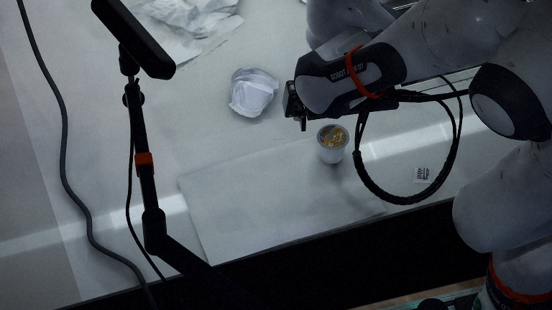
Estimate the distance that separates the flat white paper sheet at column 247, row 191 and the power cord at column 63, row 107. In metres, please.
0.31
Distance of the small container at column 333, row 150 from the lens in metres?
3.31
How far is the crumpled whitish container at column 259, row 87 from where the picture was taken in metres?
3.41
How far off is the flat white paper sheet at column 247, row 191 from whoever took this picture in metres?
3.32
